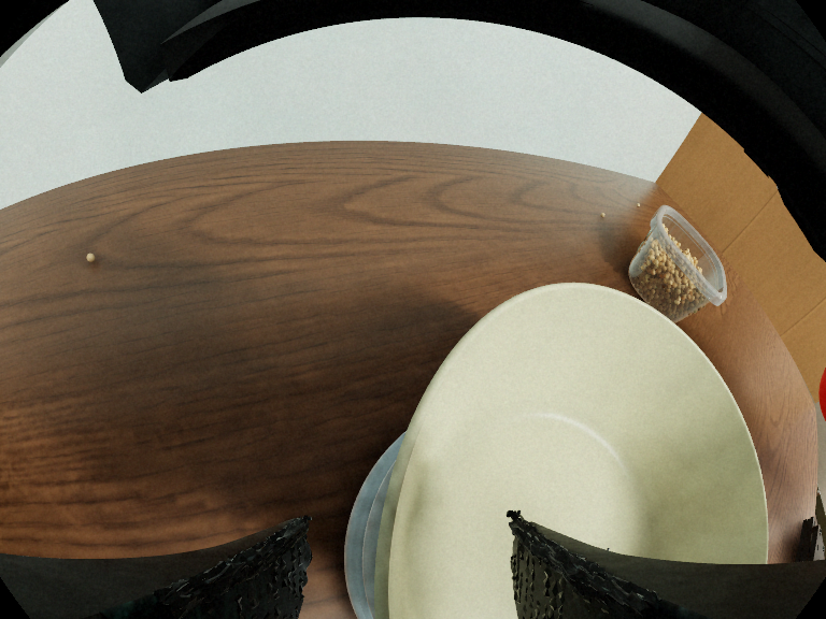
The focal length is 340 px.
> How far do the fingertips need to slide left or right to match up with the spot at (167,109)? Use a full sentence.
In the left-right direction, the spot at (167,109) is displaced from the claw by 8.1 in left.
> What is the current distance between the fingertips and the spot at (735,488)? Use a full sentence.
The gap between the jaw tips and the spot at (735,488) is about 5.9 in.
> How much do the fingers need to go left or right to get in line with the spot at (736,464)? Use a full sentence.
Relative to the jaws, the side-to-side position of the spot at (736,464) is 5.8 in right.
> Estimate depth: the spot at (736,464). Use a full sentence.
Seen from the camera, the spot at (736,464) lies at a depth of 3.6 in.
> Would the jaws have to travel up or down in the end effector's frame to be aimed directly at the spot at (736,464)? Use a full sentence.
For pointing at the spot at (736,464), the required vertical shift in the end effector's frame is down.
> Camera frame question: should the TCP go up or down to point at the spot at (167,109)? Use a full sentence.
To point straight at the spot at (167,109), the robot's hand shifts in its camera picture up.
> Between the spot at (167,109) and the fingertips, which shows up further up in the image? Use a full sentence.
In the image, the spot at (167,109) appears further up.
